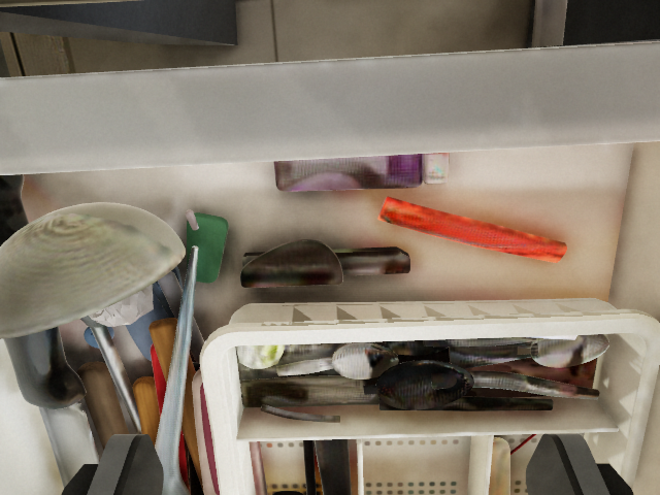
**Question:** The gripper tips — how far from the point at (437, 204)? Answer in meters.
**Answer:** roughly 0.141 meters

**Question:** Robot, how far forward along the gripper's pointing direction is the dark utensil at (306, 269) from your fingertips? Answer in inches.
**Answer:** roughly 4.3 inches

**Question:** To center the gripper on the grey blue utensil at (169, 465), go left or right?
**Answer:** left

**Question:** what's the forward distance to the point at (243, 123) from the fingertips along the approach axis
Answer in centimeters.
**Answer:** roughly 2.8 centimeters

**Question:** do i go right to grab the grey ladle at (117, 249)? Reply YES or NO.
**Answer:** NO

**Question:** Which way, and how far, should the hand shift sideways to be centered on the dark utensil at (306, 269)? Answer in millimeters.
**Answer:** left by 14 millimeters

